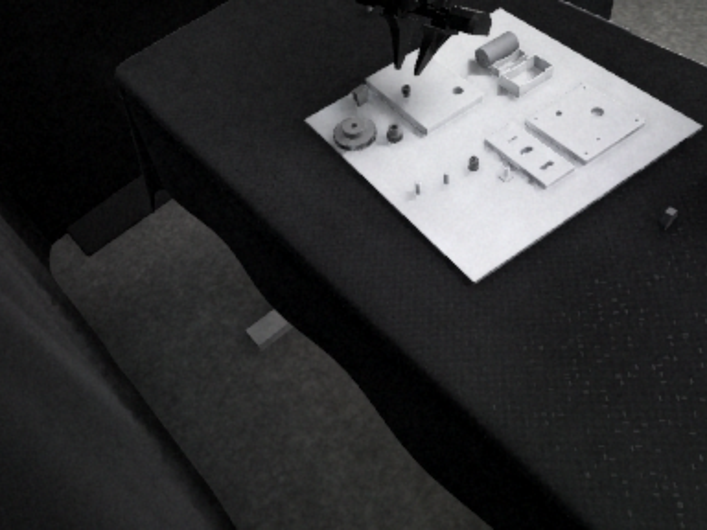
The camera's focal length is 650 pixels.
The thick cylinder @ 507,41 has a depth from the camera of 0.97 metres.
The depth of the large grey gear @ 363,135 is 0.93 metres.
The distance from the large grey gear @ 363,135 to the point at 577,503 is 0.55 metres.
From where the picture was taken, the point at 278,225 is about 0.87 metres away.
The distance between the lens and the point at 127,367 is 1.71 metres.
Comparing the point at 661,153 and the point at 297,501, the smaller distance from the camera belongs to the point at 661,153.
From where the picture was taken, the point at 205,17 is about 1.19 metres away.
